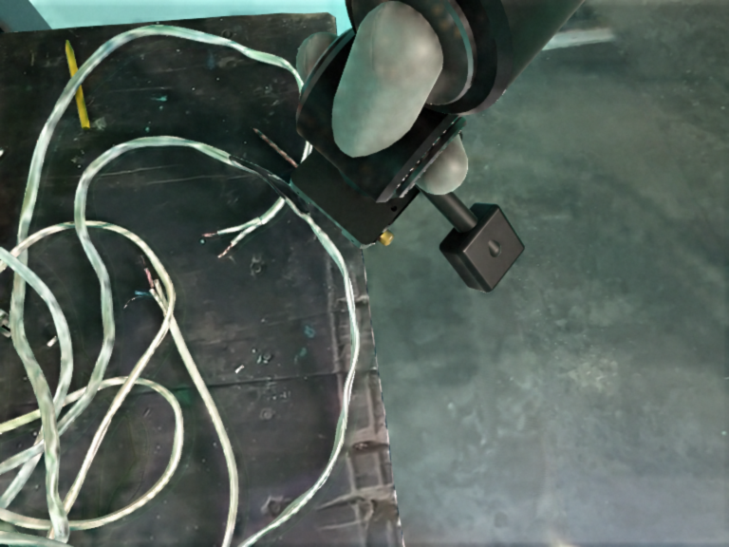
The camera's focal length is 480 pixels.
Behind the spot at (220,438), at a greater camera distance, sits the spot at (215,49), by 8.8 centimeters.
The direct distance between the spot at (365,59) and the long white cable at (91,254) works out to 35.4 centimeters.
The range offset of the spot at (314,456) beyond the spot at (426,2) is 25.7 centimeters.
